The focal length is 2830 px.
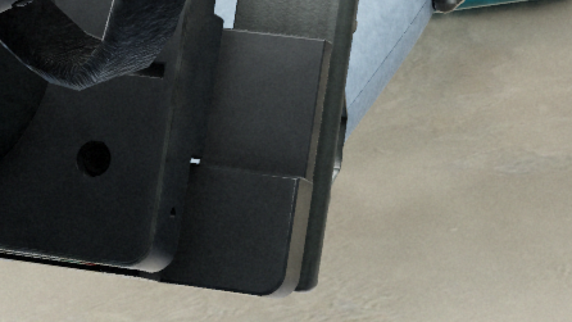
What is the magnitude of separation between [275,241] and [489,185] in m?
0.39

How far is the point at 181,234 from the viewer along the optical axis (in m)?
0.47

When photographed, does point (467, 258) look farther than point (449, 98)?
No

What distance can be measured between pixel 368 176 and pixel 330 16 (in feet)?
1.26

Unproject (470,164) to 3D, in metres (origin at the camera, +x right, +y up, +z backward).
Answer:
(0.056, -0.001, -0.861)

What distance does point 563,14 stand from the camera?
3.103 feet

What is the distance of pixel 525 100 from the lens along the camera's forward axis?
2.935ft

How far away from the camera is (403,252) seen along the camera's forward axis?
81.9 centimetres

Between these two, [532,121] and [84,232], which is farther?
[532,121]

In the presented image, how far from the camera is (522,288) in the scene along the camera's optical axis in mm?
797

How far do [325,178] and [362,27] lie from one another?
144 mm

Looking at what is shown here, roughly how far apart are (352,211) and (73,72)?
46.1 centimetres

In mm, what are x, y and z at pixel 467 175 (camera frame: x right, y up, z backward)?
(55, -4, -856)

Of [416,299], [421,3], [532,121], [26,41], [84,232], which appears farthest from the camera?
[532,121]

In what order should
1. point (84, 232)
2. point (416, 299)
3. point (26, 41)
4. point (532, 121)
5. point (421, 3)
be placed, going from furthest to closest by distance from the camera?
point (532, 121) > point (416, 299) > point (421, 3) > point (84, 232) > point (26, 41)

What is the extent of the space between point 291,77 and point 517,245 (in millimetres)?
354

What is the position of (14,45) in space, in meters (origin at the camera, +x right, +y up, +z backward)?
(-0.038, 0.016, -0.402)

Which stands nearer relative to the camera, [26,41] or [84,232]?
[26,41]

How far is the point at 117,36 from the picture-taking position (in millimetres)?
361

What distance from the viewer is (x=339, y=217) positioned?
0.84m

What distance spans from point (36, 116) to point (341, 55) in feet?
0.18

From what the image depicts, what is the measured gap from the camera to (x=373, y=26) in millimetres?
620

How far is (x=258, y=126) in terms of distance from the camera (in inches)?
18.61
